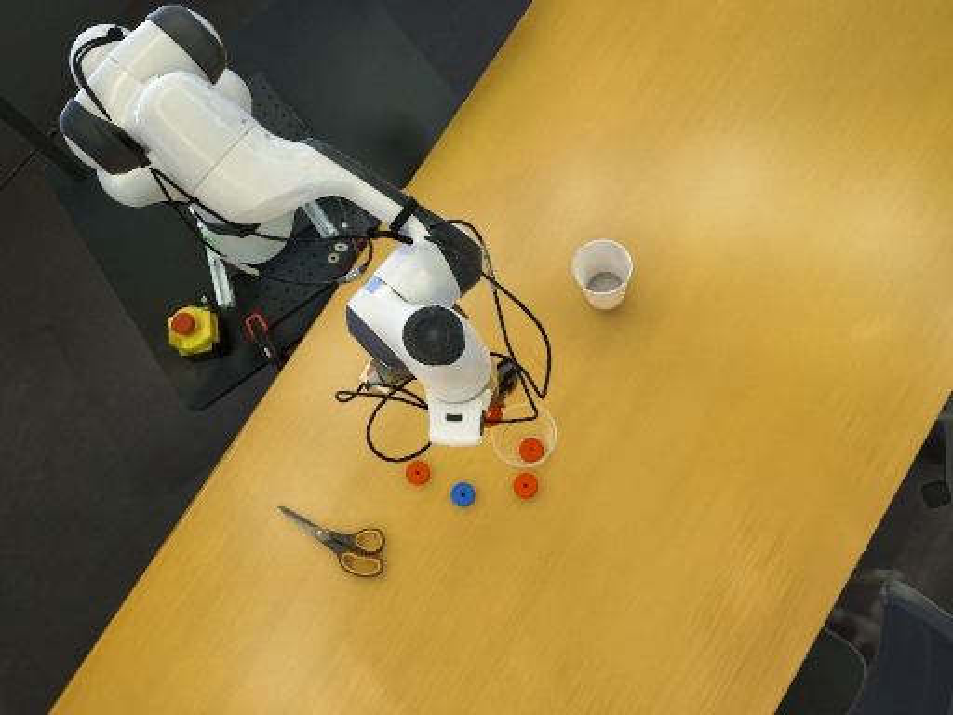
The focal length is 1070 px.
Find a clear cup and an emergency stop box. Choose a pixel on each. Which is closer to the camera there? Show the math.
Clear cup: pixel (509, 440), depth ≈ 162.8 cm
Emergency stop box: pixel (201, 343), depth ≈ 183.2 cm
Compare the depths: 162.8 < 183.2
Answer: clear cup
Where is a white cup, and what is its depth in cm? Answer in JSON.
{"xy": [609, 263], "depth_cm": 168.7}
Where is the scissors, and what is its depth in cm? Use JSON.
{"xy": [322, 539], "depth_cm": 166.2}
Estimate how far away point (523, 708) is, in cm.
154.7
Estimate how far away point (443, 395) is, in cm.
127.8
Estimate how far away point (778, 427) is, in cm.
160.8
